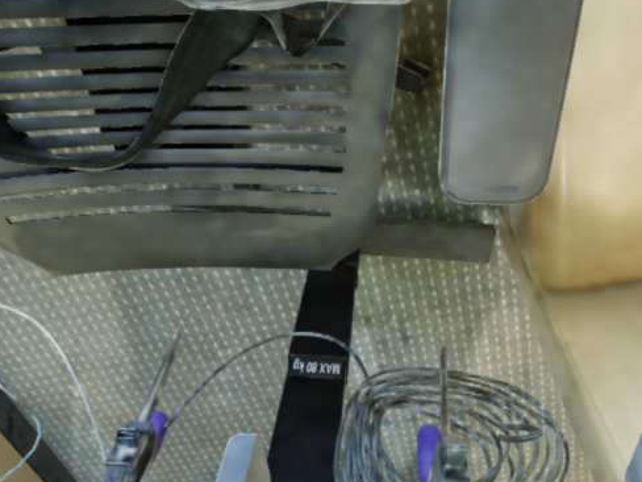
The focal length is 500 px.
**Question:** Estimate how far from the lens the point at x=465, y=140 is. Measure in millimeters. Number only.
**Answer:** 217

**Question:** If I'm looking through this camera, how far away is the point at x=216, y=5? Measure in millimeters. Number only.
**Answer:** 161

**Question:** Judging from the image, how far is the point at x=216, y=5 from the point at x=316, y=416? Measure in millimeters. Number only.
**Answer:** 459

